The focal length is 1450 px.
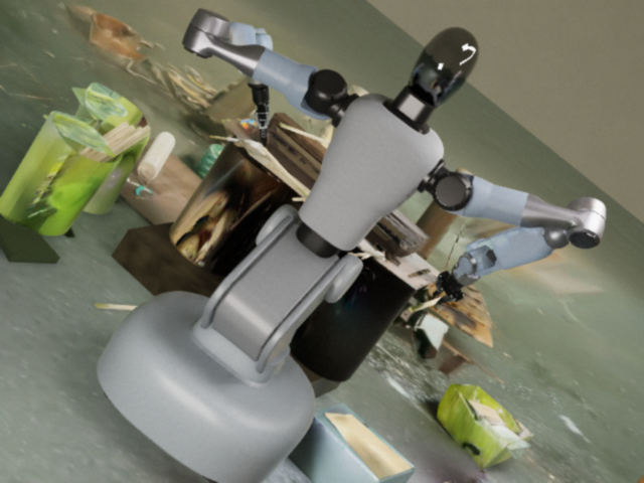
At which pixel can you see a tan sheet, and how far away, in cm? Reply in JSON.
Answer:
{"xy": [391, 464], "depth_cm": 413.9}

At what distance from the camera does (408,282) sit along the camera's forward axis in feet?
14.055

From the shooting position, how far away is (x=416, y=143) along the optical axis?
11.893ft

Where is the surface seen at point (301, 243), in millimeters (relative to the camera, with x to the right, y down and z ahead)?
(-54, 4, 3802)

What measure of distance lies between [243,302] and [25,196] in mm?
999

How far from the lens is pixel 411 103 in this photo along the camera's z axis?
365.9cm

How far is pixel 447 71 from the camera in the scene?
3.604 m

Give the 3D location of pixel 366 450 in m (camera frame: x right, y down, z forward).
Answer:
(0.127, 0.594, 4.118)

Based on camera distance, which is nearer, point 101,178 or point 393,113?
point 393,113

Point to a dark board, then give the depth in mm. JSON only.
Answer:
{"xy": [40, 252], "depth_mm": 4248}

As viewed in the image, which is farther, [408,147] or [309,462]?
[309,462]

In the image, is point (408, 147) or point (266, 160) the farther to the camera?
point (266, 160)

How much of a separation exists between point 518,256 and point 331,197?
1.702 ft

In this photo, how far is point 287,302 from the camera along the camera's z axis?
367.7 cm

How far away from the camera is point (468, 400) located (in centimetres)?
499.0

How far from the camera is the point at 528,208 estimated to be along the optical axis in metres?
3.652

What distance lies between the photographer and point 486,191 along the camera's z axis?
3671 millimetres

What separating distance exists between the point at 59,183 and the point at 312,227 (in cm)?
93.7

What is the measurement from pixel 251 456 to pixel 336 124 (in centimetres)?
87.8
